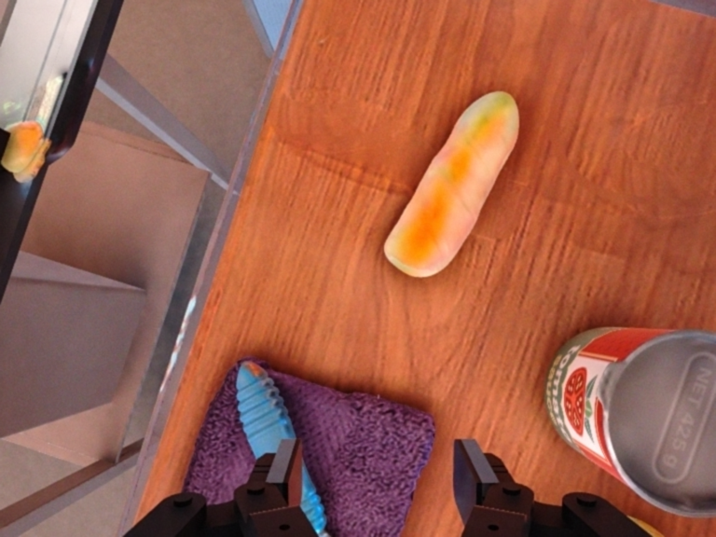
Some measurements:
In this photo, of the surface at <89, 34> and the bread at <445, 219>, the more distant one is the surface at <89, 34>.
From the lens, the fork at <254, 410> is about 27 cm away.
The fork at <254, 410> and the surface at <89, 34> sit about 22 cm from each other.
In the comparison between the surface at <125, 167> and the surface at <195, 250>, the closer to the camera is the surface at <125, 167>.
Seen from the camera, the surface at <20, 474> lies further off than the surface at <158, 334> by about 17 cm.
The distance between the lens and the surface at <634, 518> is 28 cm.
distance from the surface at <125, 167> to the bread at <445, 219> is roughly 72 cm
